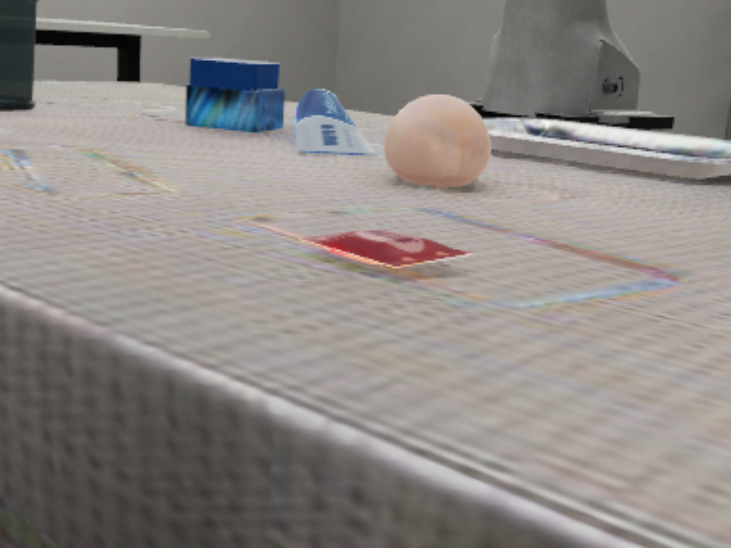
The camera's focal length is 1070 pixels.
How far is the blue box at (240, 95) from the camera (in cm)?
88.6
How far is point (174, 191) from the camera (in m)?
0.533
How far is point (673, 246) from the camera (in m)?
0.483
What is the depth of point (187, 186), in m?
0.554
